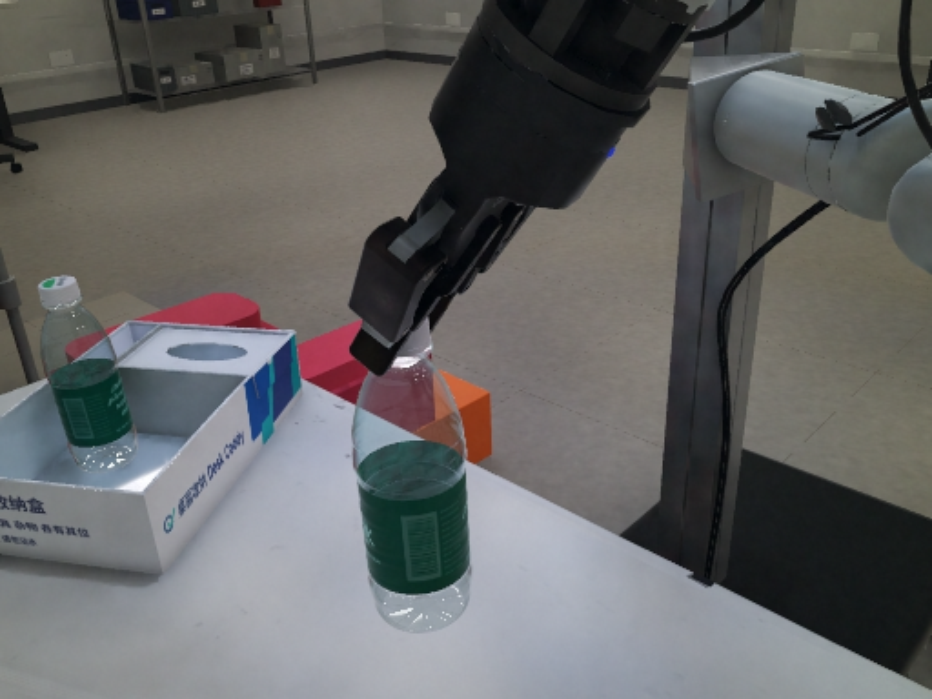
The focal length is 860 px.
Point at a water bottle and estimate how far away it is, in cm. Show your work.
Location: (392, 477)
Opposite edges: (358, 497), (465, 483)
Size in the image = √((465 − 358)² + (497 − 483)²) = 108 px
True size ≈ 5.8 cm
Depth = focal length × true size / size in the image = 860 × 5.8 / 108 = 46.2 cm
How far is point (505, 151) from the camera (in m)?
0.332
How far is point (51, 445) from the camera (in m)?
0.848
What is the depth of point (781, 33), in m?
0.922
